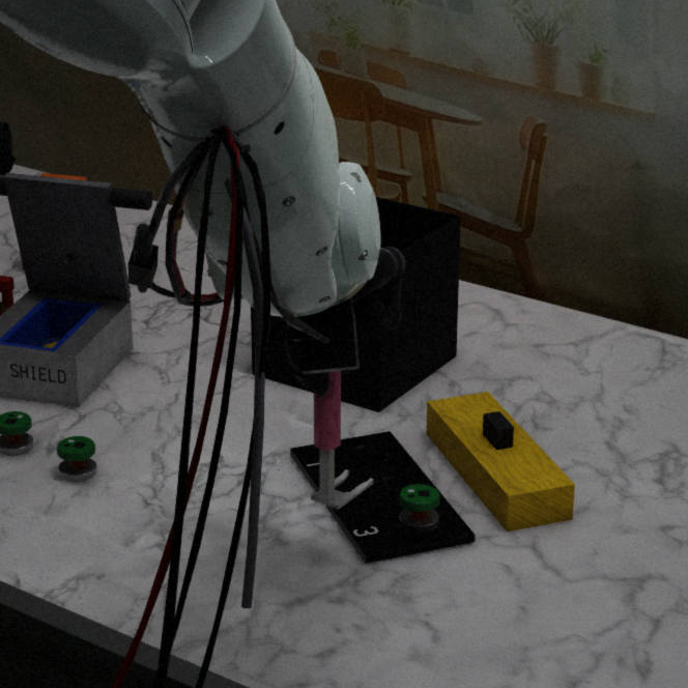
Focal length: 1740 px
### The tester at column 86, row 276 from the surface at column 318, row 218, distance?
Approx. 0.75 metres

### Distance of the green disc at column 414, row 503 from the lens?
Approx. 1.36 metres

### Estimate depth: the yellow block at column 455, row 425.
Approx. 1.47 metres

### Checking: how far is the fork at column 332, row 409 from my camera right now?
Approx. 1.28 metres

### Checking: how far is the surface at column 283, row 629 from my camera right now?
Approx. 1.26 metres

